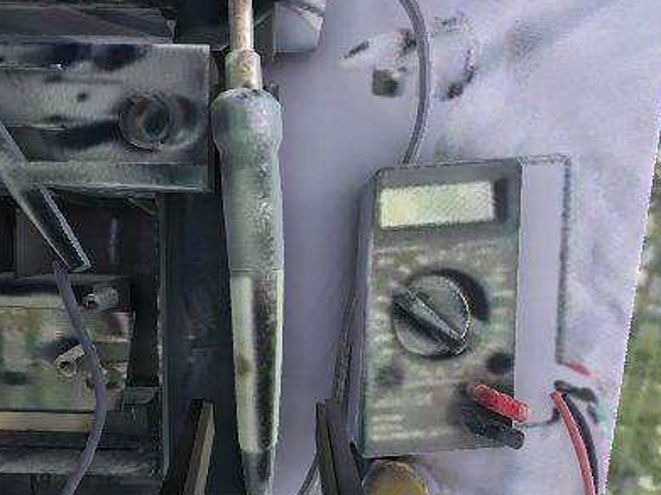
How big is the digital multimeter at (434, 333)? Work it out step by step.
True size ≈ 13.2 cm
Edge pixels: (429, 162), (439, 452)
Size in pixels = √((439 - 429)² + (452 - 162)²) = 290 px
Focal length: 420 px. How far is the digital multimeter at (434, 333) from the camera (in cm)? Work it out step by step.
Depth = focal length × true size / size in pixels = 420 × 13.2 / 290 = 19.1 cm
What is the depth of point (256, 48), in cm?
17.9
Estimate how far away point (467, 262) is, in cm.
18.7
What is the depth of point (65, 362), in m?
0.150
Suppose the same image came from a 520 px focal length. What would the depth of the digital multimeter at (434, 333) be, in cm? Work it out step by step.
Depth = focal length × true size / size in pixels = 520 × 13.2 / 290 = 23.7 cm
